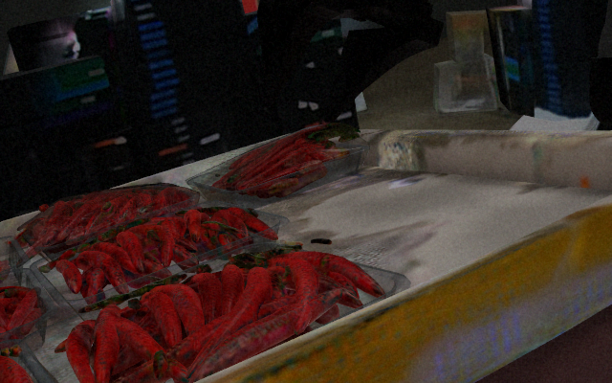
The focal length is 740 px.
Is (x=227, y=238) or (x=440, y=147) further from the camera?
(x=440, y=147)

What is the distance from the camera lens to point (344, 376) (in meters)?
0.223

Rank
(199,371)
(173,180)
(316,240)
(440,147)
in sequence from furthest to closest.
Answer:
(173,180)
(440,147)
(316,240)
(199,371)

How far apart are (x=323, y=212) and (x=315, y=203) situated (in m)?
0.030

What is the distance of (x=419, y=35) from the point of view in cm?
52.3

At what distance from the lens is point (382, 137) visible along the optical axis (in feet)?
1.841

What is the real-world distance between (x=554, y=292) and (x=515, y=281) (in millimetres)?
20

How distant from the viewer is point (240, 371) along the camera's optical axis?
8.35 inches

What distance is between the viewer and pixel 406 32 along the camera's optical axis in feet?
1.760

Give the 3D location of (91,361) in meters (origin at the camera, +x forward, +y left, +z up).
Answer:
(0.302, 0.088, -0.069)

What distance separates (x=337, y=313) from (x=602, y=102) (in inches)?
19.35

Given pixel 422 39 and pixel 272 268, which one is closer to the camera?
pixel 272 268

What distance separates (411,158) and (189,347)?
0.307 m

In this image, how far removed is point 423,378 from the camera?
0.237 metres

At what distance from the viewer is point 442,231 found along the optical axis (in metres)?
0.378

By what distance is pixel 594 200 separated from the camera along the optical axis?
36.6cm

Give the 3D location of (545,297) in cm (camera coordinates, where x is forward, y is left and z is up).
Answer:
(25.9, -8.4, -3.7)
